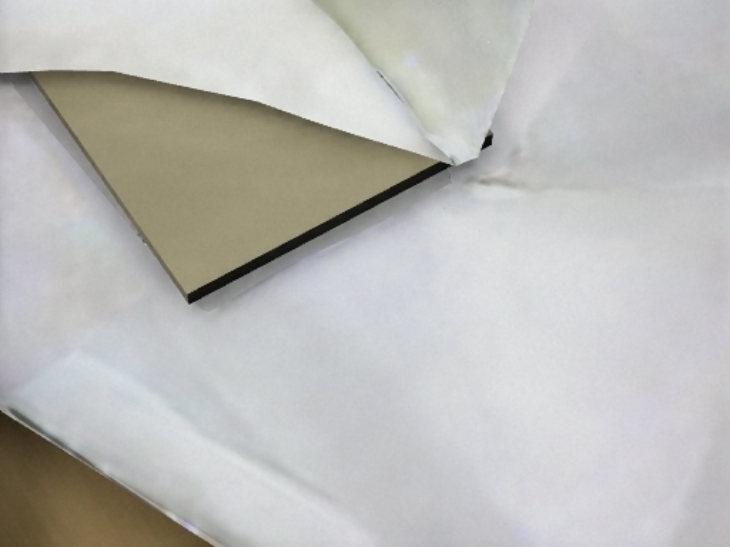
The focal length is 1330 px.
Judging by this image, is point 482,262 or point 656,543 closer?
point 656,543

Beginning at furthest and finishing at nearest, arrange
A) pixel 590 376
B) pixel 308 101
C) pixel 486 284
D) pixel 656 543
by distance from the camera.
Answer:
pixel 308 101, pixel 486 284, pixel 590 376, pixel 656 543

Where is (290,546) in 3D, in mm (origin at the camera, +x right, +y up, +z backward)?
(-16, -57, -279)

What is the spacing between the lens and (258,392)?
301mm

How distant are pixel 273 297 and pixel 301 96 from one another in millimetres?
53

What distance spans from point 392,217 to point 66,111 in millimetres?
90

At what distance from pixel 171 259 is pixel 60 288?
0.095ft

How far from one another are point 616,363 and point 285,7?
0.12 metres

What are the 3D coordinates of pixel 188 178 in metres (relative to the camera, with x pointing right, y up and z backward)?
(-0.044, 0.024, -0.331)

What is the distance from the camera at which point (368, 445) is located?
29.1 cm

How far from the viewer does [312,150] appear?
33.7 cm

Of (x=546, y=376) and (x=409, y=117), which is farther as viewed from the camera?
(x=409, y=117)

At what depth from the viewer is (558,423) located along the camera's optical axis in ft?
0.94

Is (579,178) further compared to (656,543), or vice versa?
(579,178)

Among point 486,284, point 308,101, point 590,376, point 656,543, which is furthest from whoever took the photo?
point 308,101

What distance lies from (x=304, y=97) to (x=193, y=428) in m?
0.09

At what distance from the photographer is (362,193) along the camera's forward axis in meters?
0.33

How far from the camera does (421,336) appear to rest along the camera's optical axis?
0.30 metres

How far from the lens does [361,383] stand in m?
0.30

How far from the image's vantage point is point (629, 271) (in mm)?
309

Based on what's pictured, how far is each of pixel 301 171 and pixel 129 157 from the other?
0.04 m

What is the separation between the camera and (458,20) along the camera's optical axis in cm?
30.4

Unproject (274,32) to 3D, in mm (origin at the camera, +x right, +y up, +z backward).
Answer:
(-23, 61, -336)
